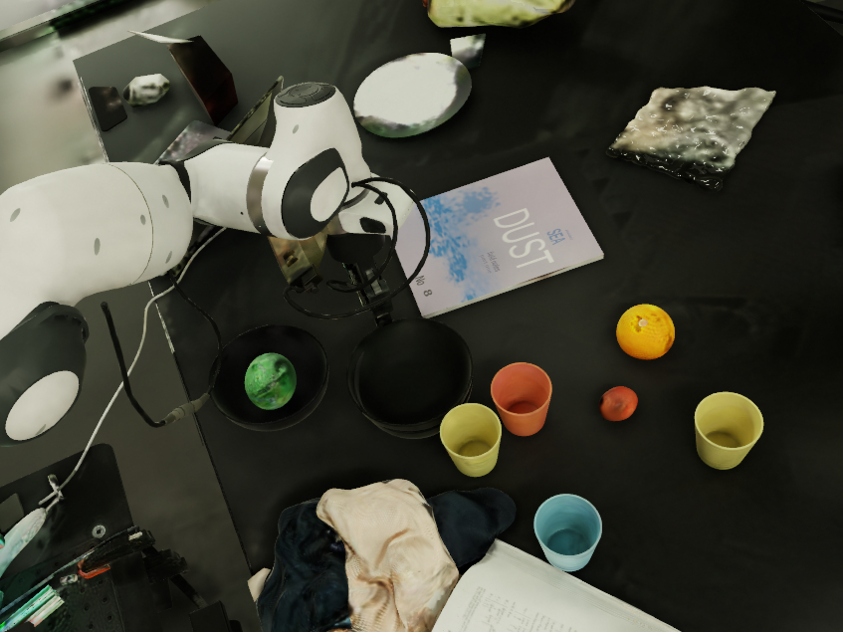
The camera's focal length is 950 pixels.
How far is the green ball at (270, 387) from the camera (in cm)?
131.7
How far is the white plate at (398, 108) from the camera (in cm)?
164.9
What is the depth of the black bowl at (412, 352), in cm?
127.4
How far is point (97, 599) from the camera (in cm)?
120.9
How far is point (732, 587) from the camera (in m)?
1.110
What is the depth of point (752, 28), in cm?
160.4
